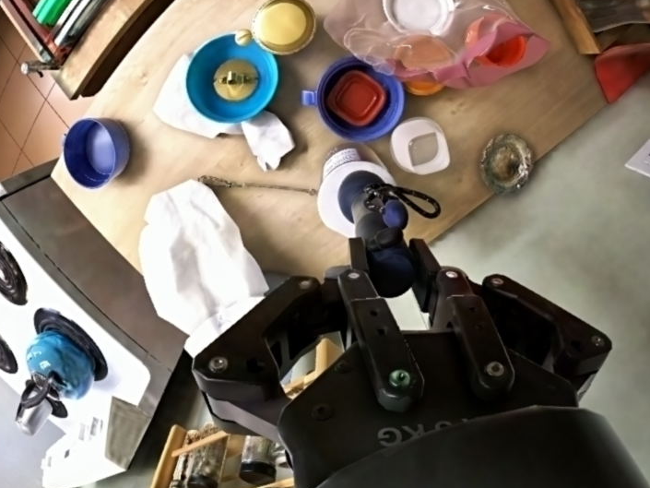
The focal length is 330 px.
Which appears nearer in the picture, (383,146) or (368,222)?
(368,222)

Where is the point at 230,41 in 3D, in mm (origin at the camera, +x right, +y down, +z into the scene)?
(-120, -254, 355)

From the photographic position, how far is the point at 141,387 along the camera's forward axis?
24.47 inches

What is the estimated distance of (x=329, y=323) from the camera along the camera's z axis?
12.4 cm

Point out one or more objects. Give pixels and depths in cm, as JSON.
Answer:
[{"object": "bright blue bowl", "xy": [213, 108], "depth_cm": 39.4}, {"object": "red triangular sheet", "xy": [613, 73], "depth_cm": 36.4}, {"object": "blue kettle", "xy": [55, 369], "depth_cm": 52.9}, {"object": "pink plastic bag", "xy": [478, 5], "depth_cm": 30.7}, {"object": "dark blue flashlight", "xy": [387, 279], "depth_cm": 15.0}, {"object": "wide blue plastic mug", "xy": [98, 158], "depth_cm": 44.1}]

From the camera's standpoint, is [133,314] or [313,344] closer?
[313,344]

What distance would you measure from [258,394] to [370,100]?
40.9 centimetres

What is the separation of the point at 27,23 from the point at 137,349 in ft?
2.348

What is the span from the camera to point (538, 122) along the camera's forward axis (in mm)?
419

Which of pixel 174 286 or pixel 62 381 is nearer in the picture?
pixel 174 286

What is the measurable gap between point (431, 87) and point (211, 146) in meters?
0.311

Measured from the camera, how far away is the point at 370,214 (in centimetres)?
19.4

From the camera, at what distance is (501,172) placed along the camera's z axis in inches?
17.57

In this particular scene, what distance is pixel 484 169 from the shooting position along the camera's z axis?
43.5 cm

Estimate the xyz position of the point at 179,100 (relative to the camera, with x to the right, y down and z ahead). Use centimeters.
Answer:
(-20.1, -19.9, 40.2)

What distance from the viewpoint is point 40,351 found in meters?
0.528

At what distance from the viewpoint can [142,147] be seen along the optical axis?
44.2cm

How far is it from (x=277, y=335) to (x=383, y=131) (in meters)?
0.352
